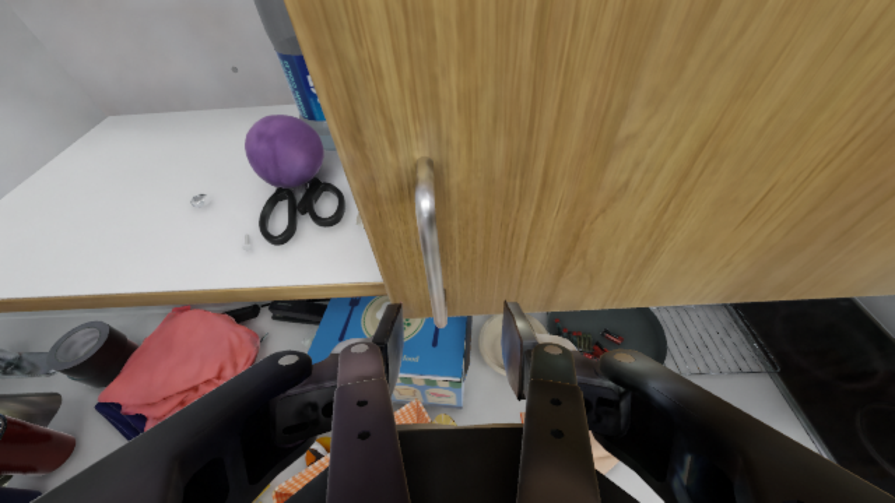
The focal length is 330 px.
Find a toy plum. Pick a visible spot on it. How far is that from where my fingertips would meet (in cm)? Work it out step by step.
Where the fingertips would meet: pixel (452, 323), depth ≈ 14.5 cm
Toy plum: pixel (281, 143), depth ≈ 28.8 cm
Ahead = object depth - fingertip depth = 28.8 - 14.5 = 14.3 cm
Right of the fingertips ≈ -14.8 cm
Down from the fingertips ≈ -12.7 cm
Straight-line distance = √(ahead² + right² + down²) = √(14.3² + (-14.8)² + (-12.7)²) = 24.2 cm
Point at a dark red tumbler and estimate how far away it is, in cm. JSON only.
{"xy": [17, 443], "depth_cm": 57.3}
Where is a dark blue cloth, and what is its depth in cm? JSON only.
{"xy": [113, 410], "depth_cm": 69.6}
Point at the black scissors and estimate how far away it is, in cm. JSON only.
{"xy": [319, 187], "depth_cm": 32.0}
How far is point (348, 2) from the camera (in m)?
0.10
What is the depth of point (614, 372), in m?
0.09
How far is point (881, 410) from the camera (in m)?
0.62
